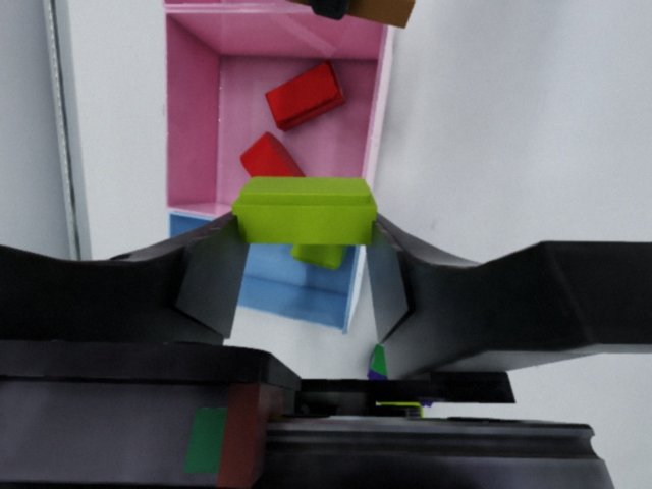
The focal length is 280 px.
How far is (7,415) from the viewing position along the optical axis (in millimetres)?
25

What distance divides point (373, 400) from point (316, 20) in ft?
0.758

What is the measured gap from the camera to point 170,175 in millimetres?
237

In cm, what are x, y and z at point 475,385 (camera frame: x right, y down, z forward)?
(3.8, 3.5, 7.1)

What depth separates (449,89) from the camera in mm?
238

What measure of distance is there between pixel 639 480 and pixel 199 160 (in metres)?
0.512

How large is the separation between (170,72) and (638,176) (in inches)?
14.78

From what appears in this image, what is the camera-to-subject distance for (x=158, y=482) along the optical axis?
23mm

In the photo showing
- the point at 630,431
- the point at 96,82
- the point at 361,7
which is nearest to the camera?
the point at 361,7

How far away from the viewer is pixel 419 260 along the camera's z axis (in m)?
0.076

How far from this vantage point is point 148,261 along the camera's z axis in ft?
0.227

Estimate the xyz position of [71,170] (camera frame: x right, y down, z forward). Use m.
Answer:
(-0.339, -0.099, 0.375)

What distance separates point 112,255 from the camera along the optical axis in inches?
14.13

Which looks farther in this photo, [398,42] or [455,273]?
[398,42]

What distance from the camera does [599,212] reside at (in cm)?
23.0

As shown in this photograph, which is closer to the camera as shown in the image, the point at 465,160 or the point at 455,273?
the point at 455,273

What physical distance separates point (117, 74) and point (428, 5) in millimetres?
323

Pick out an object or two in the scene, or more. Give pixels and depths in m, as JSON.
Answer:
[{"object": "yellowish green toy brick", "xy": [337, 220], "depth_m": 0.125}, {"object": "red toy brick", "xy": [287, 109], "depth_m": 0.245}]
